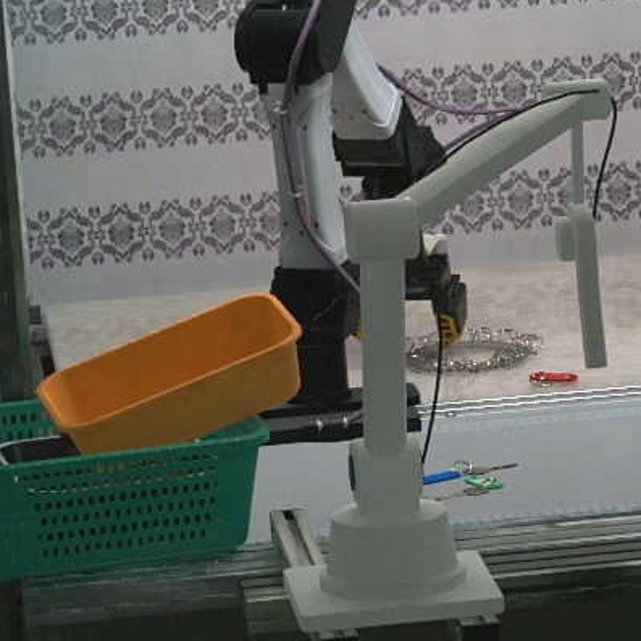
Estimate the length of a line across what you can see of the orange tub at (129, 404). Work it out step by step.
Actual size ≈ 22.7 cm
Edge pixels: (63, 431), (301, 333)
Size in the image = √((301 - 63)² + (431 - 333)²) = 257 px
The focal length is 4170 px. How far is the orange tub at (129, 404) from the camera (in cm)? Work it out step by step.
Distance = focal length · actual size / size in the image = 4170 · 22.7 / 257 = 368.3 cm
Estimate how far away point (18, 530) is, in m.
3.619
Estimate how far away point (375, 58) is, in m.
4.931
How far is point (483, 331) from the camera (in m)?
4.514
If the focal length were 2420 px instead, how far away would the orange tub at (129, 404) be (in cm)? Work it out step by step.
Distance = focal length · actual size / size in the image = 2420 · 22.7 / 257 = 213.8 cm
